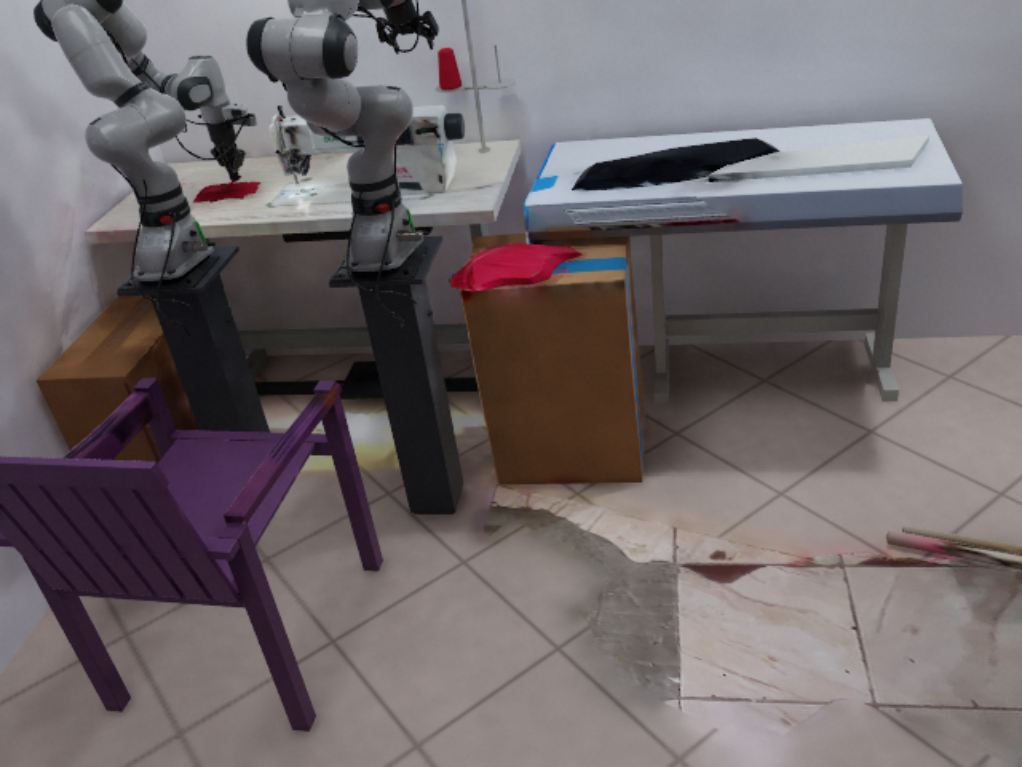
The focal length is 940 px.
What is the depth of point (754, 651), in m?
2.175
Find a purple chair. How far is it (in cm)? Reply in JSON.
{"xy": [139, 548], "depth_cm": 181.3}
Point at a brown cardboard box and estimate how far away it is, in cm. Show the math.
Position in the image: (526, 371)
Opposite edges: (474, 370), (640, 356)
Apparent size = sqrt((640 - 474)^2 + (370 - 356)^2) = 167 px
True size: about 46.9 cm
Distance from the camera = focal length * true size / apparent size = 940 * 46.9 / 167 = 264.0 cm
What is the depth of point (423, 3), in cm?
279.1
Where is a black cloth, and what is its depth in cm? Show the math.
Position in the image: (657, 166)
Opposite edges: (576, 181), (775, 148)
Apparent size = sqrt((775 - 576)^2 + (181 - 148)^2) = 202 px
True size: about 56.6 cm
Distance from the camera = focal length * true size / apparent size = 940 * 56.6 / 202 = 263.4 cm
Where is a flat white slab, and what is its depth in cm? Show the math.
Position in the image: (780, 165)
Opposite edges: (709, 174), (922, 150)
Apparent size = sqrt((922 - 709)^2 + (174 - 150)^2) = 214 px
True size: about 56.3 cm
Distance from the camera = focal length * true size / apparent size = 940 * 56.3 / 214 = 247.3 cm
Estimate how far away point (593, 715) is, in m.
2.082
